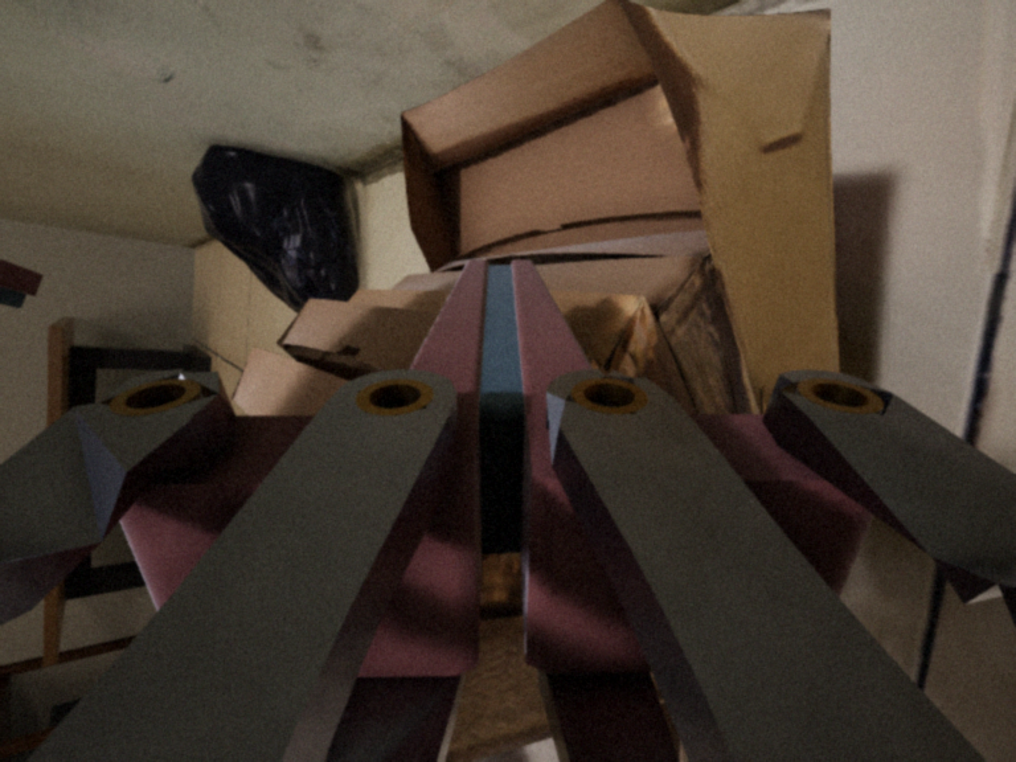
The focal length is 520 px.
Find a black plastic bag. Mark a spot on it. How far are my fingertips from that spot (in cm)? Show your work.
Where the fingertips would meet: at (500, 313), depth ≈ 10.6 cm
Black plastic bag: at (252, 208), depth ≈ 56.0 cm
Forward = object depth − fingertip depth = 56.0 − 10.6 = 45.4 cm
Right of the fingertips ≈ -27.6 cm
Down from the fingertips ≈ -17.4 cm
Total distance = √(forward² + right² + down²) = √(45.4² + (-27.6)² + (-17.4)²) = 55.9 cm
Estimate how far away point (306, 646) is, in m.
0.021
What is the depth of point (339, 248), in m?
0.596
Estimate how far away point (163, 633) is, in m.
0.021
